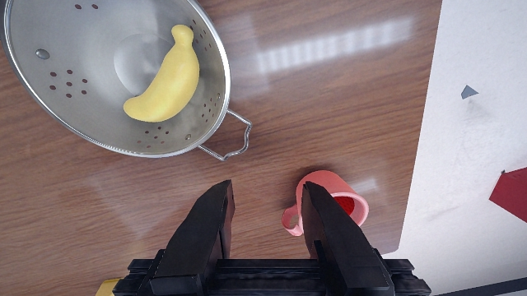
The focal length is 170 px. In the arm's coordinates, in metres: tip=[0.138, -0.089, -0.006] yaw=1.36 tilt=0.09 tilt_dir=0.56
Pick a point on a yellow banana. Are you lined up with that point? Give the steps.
Yellow banana: at (159, 103)
Spot straight below the gripper: (261, 143)
Offset right in the image ~ -0.065 m
Offset up in the image ~ 0.045 m
Image right, in the arm's axes = (cos(yaw), sin(yaw)) = (cos(1.36), sin(1.36)) = (0.209, 0.978)
Image up, in the arm's axes = (-sin(yaw), cos(yaw)) = (-0.978, 0.209)
Move = offset right * image right + offset up * image up = -0.065 * (0.209, 0.978) + 0.045 * (-0.978, 0.209) = (-0.058, -0.054) m
Target = tip + move = (0.138, -0.089) + (-0.058, -0.054) = (0.080, -0.143) m
Distance to move = sqrt((-0.058)**2 + (-0.054)**2) = 0.079 m
Lined up (within 0.02 m)? 0.079 >= 0.02, so no
